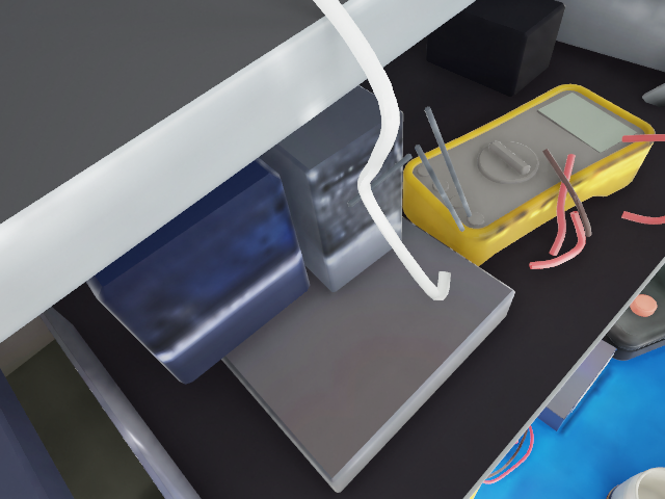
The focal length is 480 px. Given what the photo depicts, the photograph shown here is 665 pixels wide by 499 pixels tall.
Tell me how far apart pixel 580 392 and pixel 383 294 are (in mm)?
514

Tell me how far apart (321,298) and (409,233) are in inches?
2.99

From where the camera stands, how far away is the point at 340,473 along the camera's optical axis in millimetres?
244

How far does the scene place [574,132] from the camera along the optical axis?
34.8 centimetres

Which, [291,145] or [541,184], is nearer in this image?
[291,145]

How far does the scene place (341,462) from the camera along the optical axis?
24.6cm

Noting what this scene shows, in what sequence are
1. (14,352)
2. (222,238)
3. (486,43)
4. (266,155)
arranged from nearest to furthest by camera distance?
(222,238) → (266,155) → (14,352) → (486,43)

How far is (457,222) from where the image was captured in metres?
0.297

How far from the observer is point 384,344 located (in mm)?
281

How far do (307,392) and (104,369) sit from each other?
148mm

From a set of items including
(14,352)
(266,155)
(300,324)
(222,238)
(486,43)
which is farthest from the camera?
(486,43)

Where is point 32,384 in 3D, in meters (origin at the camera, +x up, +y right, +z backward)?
(-0.092, -0.206, -0.321)

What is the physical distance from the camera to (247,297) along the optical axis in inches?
10.35

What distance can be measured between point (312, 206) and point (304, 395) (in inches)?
4.22

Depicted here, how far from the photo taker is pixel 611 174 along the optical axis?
1.106 ft

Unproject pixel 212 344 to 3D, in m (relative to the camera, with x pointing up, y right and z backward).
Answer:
(-0.053, -0.067, -0.266)

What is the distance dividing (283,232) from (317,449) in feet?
0.376

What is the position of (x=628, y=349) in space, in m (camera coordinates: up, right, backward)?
(-0.144, 0.424, -0.713)

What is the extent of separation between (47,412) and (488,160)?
0.341m

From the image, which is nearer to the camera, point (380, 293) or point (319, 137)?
point (319, 137)

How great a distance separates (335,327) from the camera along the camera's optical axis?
0.291 meters

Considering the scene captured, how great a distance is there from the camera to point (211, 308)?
0.807 ft

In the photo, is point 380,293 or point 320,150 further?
point 380,293
